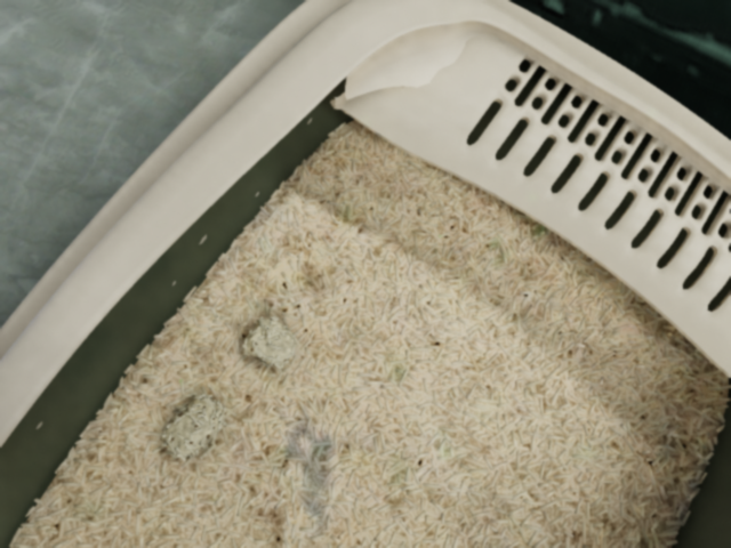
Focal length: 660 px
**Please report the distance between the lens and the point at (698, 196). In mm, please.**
252 mm

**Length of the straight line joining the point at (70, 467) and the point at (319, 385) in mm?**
104 mm

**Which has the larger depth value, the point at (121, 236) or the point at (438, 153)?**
The point at (438, 153)

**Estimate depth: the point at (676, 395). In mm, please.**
304 mm

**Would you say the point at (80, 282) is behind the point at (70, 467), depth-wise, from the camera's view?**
Nope

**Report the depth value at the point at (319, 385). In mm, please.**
286 mm

